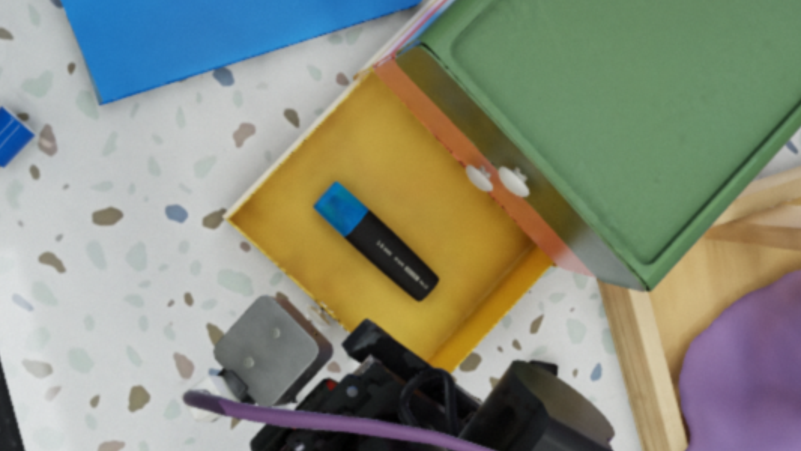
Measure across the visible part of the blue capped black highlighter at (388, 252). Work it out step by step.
True span ≈ 7.3 cm
Edge pixels: (357, 224), (431, 291)
Span in pixels = √((431 − 357)² + (291 − 224)²) = 100 px
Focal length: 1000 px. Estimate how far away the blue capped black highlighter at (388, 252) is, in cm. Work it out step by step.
Distance from the camera = focal length × true span / span in pixels = 1000 × 7.3 / 100 = 73.0 cm
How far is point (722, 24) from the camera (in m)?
0.543
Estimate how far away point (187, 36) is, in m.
0.662
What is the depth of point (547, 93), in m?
0.523
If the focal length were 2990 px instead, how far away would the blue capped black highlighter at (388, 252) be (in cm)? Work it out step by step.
Distance from the camera = focal length × true span / span in pixels = 2990 × 7.3 / 100 = 218.3 cm
